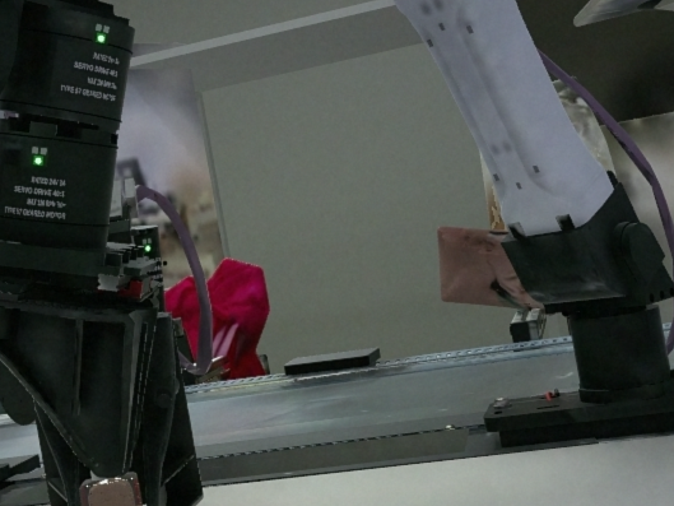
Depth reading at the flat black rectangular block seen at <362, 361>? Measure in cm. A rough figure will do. 122 centimeters.
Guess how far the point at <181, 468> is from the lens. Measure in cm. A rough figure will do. 57 centimeters.
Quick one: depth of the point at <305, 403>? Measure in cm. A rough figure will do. 111 centimeters.
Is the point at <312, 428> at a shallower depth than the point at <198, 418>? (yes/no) Yes.
